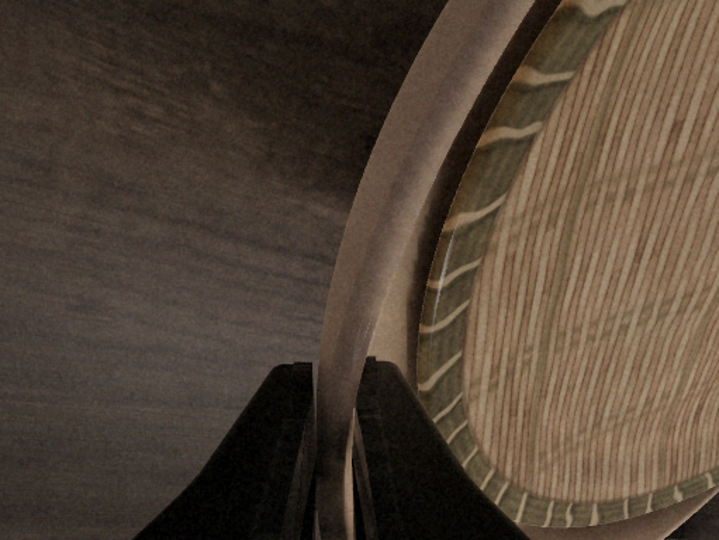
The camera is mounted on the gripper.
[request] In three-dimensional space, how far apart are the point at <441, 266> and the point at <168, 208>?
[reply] My estimate is 10.6 centimetres.
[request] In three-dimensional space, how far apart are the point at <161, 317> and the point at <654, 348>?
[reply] My estimate is 13.3 centimetres.
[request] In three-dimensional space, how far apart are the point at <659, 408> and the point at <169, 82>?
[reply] My estimate is 14.8 centimetres.
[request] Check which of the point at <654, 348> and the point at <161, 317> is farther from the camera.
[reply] The point at <161, 317> is farther.
